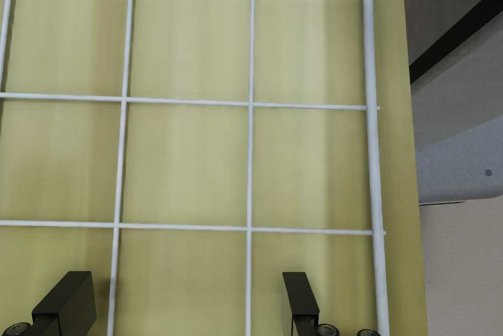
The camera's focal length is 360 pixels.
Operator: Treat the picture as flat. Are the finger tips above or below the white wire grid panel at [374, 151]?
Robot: below
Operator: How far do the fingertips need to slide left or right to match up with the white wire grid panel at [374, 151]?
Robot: 6.8 cm to the right
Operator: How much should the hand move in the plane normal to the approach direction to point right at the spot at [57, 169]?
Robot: 5.4 cm to the left and 3.4 cm up
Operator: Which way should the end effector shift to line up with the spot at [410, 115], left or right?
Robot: right
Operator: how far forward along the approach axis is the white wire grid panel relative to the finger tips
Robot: about 3.4 cm
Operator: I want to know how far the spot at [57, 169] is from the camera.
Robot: about 13.8 cm
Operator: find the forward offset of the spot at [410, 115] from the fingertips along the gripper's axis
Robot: about 4.5 cm
